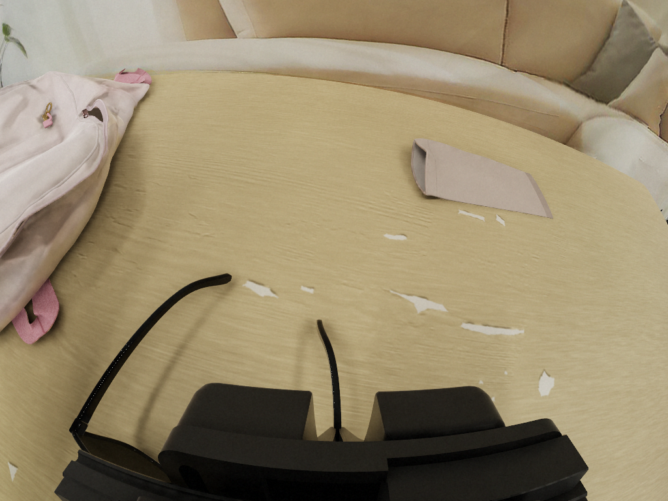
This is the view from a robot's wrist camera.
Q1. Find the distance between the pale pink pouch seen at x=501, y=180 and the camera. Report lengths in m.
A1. 0.315 m.

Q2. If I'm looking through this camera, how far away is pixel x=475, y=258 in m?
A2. 0.256 m.

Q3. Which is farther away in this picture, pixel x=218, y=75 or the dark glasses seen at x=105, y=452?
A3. Pixel x=218, y=75.

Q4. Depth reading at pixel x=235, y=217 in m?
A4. 0.261 m.

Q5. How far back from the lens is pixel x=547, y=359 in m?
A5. 0.202 m.

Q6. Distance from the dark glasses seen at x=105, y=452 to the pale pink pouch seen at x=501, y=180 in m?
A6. 0.422 m.

